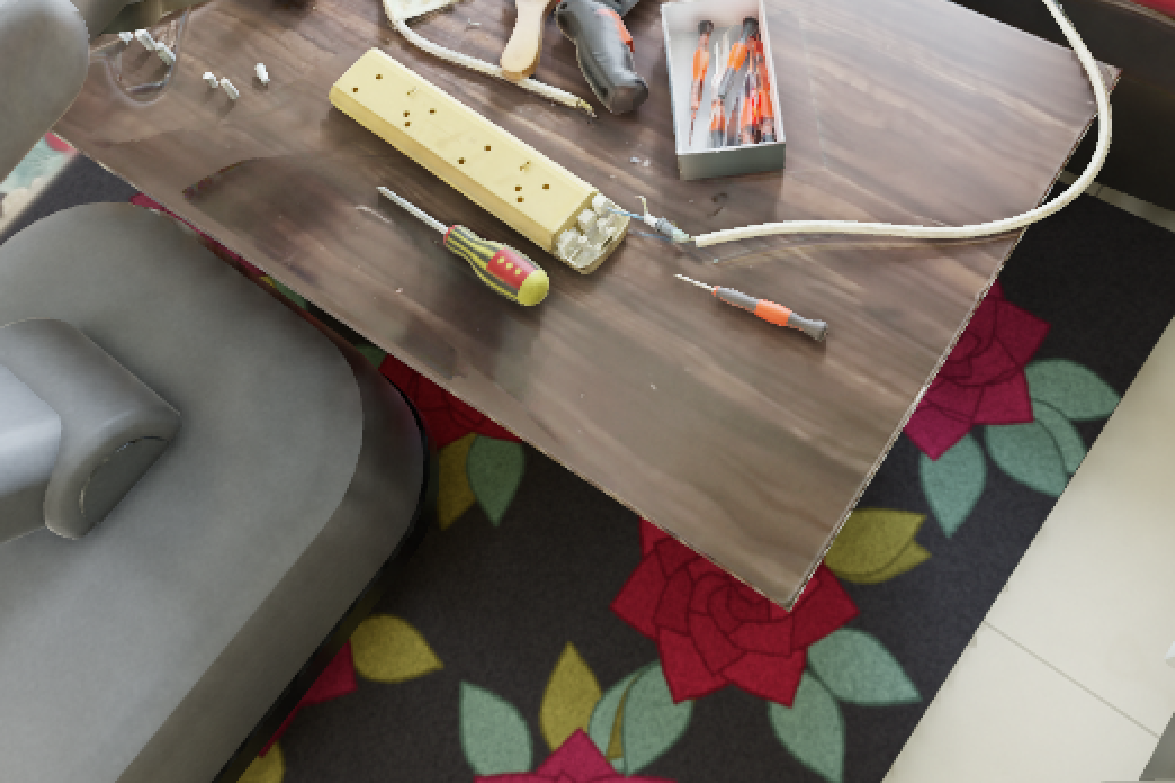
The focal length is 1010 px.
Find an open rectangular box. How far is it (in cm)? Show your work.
Location: (748, 158)
Edges: (670, 93), (776, 78)
Apparent size = sqrt((776 - 670)^2 + (93 - 78)^2) = 107 px
Physical size: about 9.3 cm
Depth = focal length * physical size / apparent size = 1010 * 9.3 / 107 = 87.8 cm
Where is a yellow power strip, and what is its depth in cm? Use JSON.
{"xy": [581, 239], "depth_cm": 80.3}
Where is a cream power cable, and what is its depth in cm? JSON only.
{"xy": [1059, 10], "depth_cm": 84.3}
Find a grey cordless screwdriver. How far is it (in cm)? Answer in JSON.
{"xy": [622, 93], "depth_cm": 83.9}
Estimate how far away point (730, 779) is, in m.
1.058
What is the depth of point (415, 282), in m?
0.826
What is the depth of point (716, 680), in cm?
110.0
